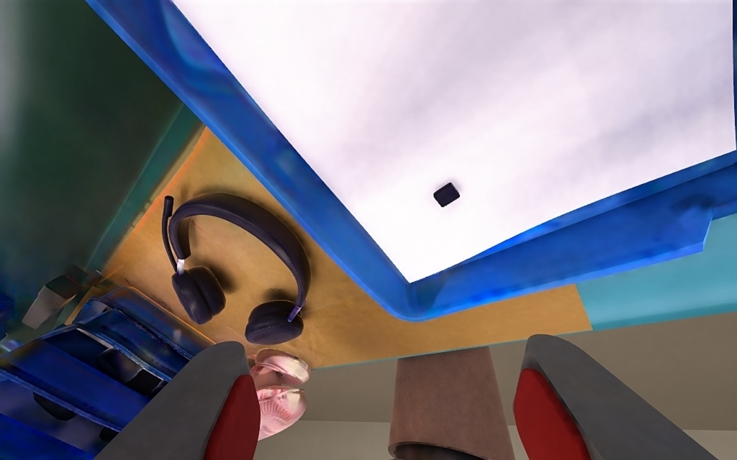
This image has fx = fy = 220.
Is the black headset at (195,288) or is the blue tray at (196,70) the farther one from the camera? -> the black headset
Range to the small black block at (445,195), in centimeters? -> 15.2 centimeters
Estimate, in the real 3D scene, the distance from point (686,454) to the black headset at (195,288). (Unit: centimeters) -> 33.0 centimeters
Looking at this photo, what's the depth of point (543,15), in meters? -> 0.103 meters
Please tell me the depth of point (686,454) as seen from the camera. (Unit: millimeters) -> 52 millimeters
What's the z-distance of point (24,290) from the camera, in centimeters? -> 49.5 centimeters
